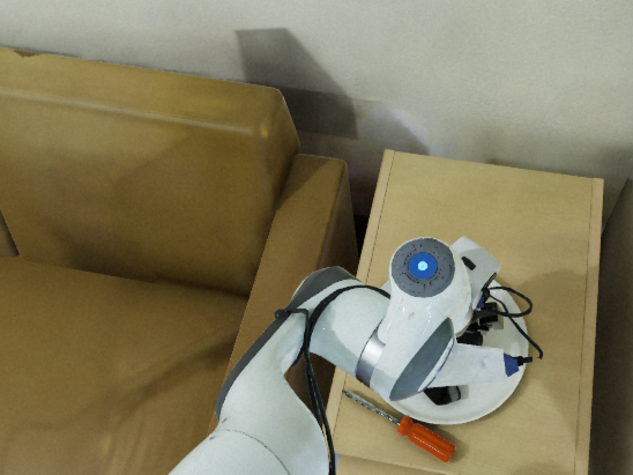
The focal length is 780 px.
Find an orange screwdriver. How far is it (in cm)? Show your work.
Position in the image: (426, 436)
Endpoints: (347, 390), (452, 455)
Apparent span = √((452 - 347)² + (455 - 390)²) = 123 px
Actual span ≈ 18.3 cm
Distance = focal length × actual span / apparent span = 780 × 18.3 / 123 = 116.0 cm
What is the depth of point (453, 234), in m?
1.34
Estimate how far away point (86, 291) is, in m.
1.62
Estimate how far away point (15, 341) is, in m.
1.56
